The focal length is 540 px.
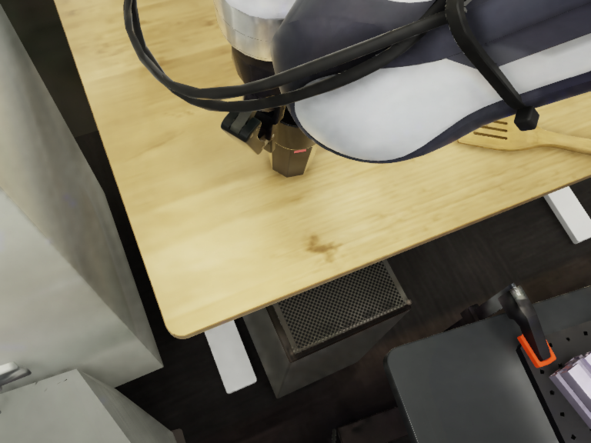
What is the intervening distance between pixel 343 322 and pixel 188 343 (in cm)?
61.2

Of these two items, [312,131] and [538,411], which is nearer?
[312,131]

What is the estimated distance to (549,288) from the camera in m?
1.49

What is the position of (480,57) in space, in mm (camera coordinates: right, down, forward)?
(65, -58, 190)

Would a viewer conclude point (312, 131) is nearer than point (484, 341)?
Yes

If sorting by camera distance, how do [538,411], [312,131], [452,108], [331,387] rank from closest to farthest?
[452,108], [312,131], [538,411], [331,387]

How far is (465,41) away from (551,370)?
57.7cm

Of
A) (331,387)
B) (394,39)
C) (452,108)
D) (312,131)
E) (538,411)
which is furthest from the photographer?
(331,387)

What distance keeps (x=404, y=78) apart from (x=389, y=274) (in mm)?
723

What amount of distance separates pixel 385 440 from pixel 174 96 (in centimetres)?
91.8

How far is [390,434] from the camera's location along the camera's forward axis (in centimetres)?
123.2

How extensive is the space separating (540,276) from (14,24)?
178.7cm

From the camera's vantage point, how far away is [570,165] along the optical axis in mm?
712

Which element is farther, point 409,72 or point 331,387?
point 331,387

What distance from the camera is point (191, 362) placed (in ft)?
4.40

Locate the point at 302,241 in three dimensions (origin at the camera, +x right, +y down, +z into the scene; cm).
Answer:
(0.9, 2.3, 63.7)

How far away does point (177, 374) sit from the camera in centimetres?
132.6

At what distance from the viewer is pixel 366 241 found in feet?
2.11

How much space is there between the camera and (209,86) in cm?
71.3

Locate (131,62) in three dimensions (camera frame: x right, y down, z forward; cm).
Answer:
(-21.9, -21.2, 71.8)

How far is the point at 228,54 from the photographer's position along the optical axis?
0.74 m

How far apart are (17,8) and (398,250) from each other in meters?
1.69

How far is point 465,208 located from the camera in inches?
26.50
